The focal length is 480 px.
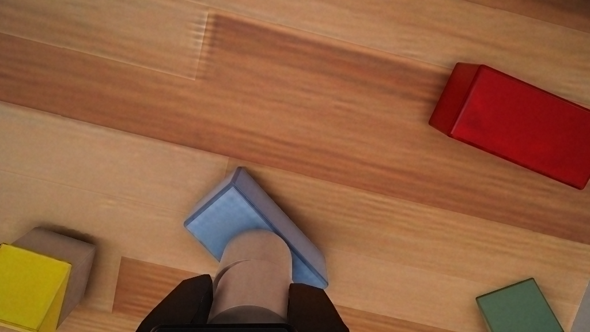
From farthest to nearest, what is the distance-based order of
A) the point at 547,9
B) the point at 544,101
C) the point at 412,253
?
the point at 412,253
the point at 547,9
the point at 544,101

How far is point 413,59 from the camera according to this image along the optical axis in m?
0.205

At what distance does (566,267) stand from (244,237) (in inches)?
6.20

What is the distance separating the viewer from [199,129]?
8.36 inches

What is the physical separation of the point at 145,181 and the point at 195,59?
60 millimetres

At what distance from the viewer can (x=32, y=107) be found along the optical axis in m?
0.210

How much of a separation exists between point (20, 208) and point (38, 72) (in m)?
0.064

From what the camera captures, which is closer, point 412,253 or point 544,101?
point 544,101

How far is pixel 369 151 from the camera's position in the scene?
215mm

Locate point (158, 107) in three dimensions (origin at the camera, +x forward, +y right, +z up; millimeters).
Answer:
(210, -60, 26)

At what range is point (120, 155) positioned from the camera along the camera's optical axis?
8.47 inches

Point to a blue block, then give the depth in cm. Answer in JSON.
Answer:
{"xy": [239, 196], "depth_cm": 19.0}

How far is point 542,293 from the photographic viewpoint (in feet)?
0.737

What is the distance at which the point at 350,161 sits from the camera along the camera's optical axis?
0.708 ft

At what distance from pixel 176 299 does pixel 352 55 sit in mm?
124

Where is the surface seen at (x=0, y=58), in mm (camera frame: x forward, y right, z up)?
(205, -126, 46)

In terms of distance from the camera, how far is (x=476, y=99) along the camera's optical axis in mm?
179

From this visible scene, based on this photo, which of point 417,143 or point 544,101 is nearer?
point 544,101
